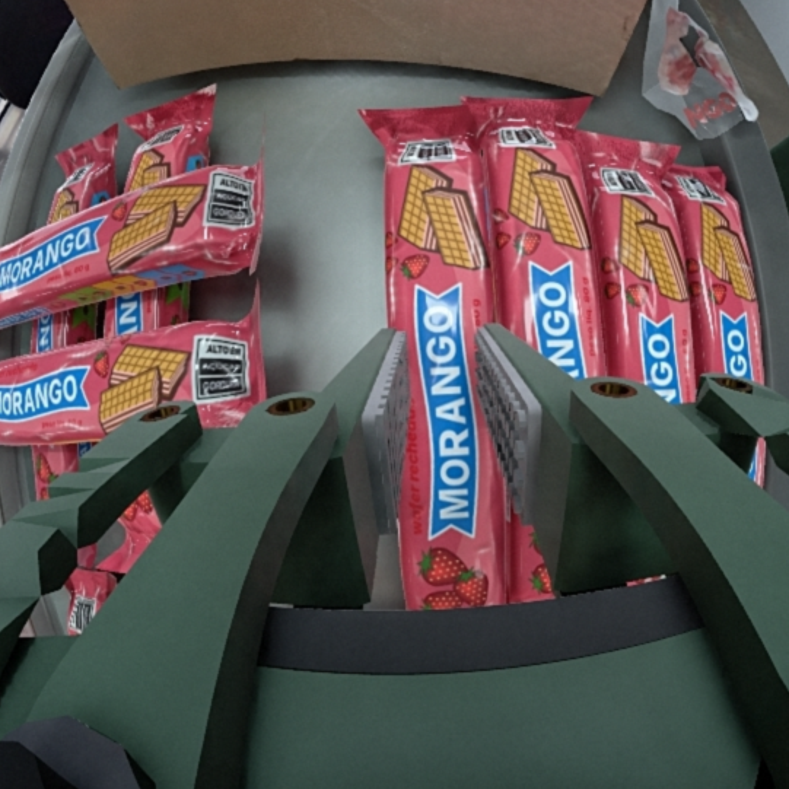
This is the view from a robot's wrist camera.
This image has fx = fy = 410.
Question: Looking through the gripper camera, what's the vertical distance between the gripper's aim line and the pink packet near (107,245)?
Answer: 50mm up

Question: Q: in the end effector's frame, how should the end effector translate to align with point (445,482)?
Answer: 1mm to the right, then 45mm down

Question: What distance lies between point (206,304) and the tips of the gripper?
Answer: approximately 127mm

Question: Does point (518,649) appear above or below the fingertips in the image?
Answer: below

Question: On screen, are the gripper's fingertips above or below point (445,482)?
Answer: above

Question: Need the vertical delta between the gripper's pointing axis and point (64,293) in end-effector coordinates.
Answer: 35mm up

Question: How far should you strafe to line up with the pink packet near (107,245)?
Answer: 130mm to the left

